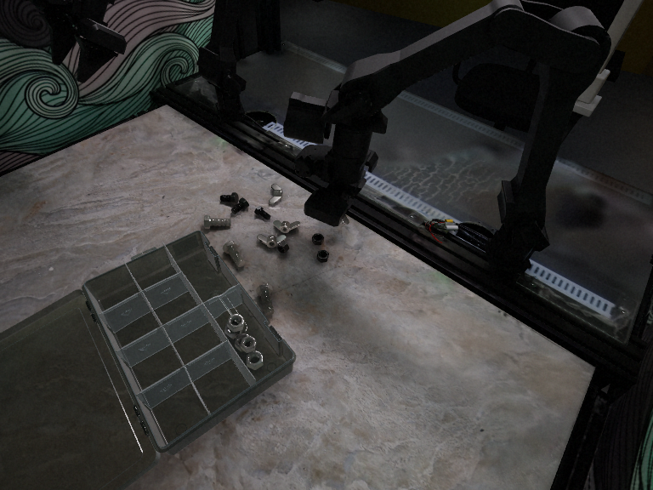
Determine whether the screw located at (264,292) or the point at (220,231) is closer to the camera.
The nearer one is the screw located at (264,292).
Guess how far the point at (201,98) is from the lens. Give it in mm.
1050 mm.
Camera-to-point at (486,415) range? Give it in mm.
546 mm.
What is the true 3D distance from the point at (220,231) to the screw located at (264,292)? Give it in mm.
Around 179 mm.
farther from camera: the point at (540,67) or the point at (393,111)?
The point at (393,111) is further away.
